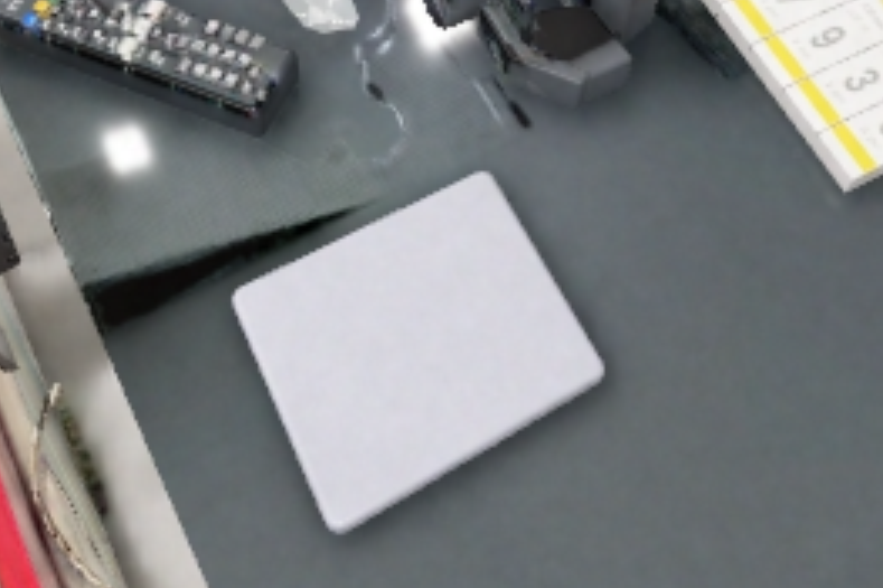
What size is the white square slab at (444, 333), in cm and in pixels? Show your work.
True size ~ 13.6 cm
Edge pixels: (281, 416), (553, 279)
Size in pixels = sqrt((553 - 281)**2 + (416 - 279)**2) = 305 px
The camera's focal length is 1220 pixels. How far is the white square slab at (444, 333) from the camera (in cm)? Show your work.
Depth = focal length * true size / size in pixels = 1220 * 13.6 / 305 = 54.4 cm
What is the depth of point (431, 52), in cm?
62.7
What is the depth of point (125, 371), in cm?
53.8
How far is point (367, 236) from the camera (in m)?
0.56
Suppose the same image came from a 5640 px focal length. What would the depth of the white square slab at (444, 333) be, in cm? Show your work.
Depth = focal length * true size / size in pixels = 5640 * 13.6 / 305 = 251.5 cm
